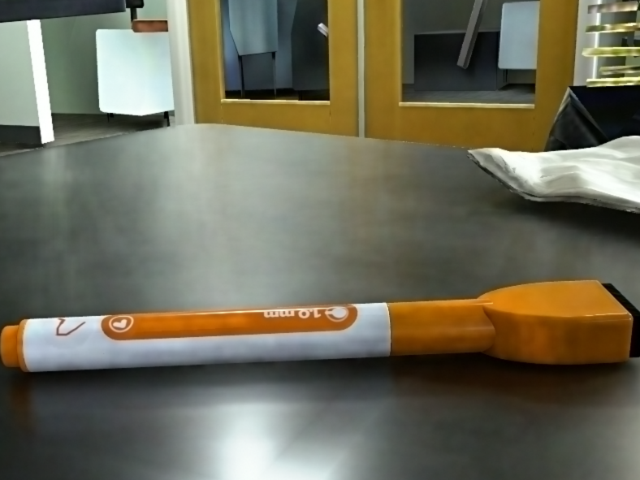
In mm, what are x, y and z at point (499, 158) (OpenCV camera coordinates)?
(59, -27, 292)

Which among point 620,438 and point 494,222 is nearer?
point 620,438

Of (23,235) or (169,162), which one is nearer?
(23,235)

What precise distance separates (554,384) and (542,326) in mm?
11

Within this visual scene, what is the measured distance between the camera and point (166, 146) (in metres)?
0.412

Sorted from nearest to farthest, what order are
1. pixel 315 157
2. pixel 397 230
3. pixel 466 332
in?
pixel 466 332
pixel 397 230
pixel 315 157

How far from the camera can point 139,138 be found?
0.439 metres

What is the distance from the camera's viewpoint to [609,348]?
16.1cm

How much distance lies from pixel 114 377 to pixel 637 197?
6.68 inches

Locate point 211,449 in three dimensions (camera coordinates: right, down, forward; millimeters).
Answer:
(-17, 34, 136)

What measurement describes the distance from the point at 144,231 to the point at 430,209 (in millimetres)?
90

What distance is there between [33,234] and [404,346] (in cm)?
14.9

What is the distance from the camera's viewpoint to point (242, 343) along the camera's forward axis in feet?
0.530

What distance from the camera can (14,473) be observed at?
0.427 ft

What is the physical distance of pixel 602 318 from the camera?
160mm

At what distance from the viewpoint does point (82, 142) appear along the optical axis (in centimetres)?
43.4

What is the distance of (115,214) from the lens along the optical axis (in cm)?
28.7

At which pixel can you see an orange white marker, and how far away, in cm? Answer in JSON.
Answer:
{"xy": [222, 331], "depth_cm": 16.1}
